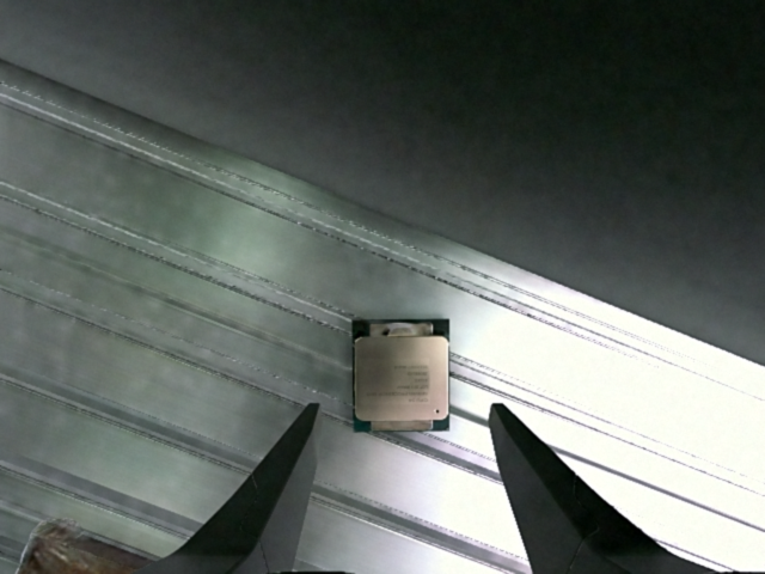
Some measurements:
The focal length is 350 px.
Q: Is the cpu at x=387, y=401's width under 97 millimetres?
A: yes
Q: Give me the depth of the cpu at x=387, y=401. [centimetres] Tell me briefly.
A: The camera is separated from the cpu at x=387, y=401 by 16 centimetres.
